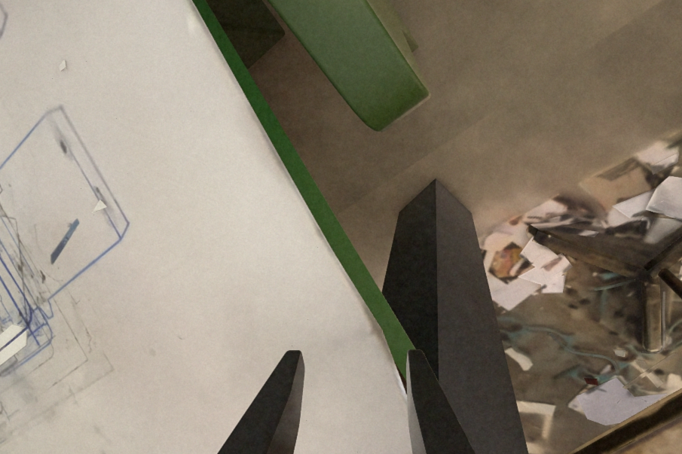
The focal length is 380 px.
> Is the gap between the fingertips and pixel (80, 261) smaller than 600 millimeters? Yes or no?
yes
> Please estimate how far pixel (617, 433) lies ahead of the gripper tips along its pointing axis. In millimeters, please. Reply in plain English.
Moving straight along its axis, the tool tip reaches the level of pixel (617, 433) after 99 millimeters.
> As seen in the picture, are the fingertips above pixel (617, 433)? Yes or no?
Yes.
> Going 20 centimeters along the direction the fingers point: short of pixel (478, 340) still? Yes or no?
yes
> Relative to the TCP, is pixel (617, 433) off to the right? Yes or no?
yes
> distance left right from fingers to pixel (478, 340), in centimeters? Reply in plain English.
Measured sideways from the fingers, the position of pixel (478, 340) is 14.2 centimeters to the right.
